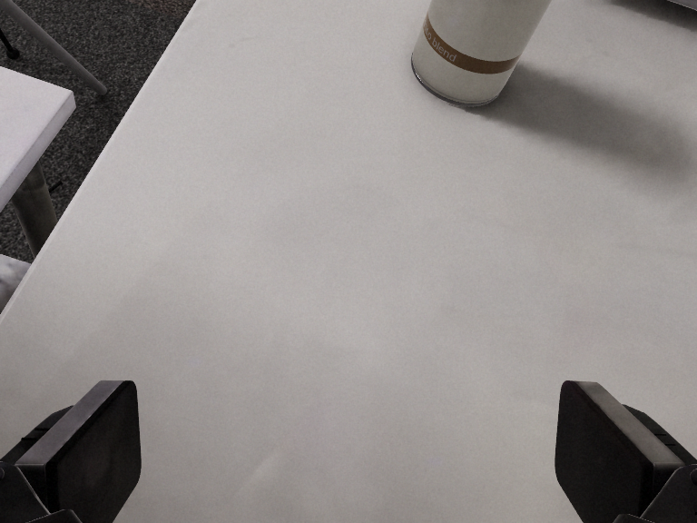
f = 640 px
please estimate depth for the spot at pixel (521, 232) Roughly 0.412 m.
What's the length of the vector from the spot at pixel (263, 57) to the spot at pixel (456, 397)? About 0.264 m.
What is the depth value of the spot at pixel (263, 57)? 0.445 m.
I need the depth offset of the spot at pixel (451, 444) relative to the spot at pixel (577, 385), please. By about 0.206 m.
Depth of the spot at pixel (625, 174) from the viewer? 0.460 m.
depth check: the spot at pixel (316, 152) beyond the spot at pixel (456, 397)? Return a boolean. True
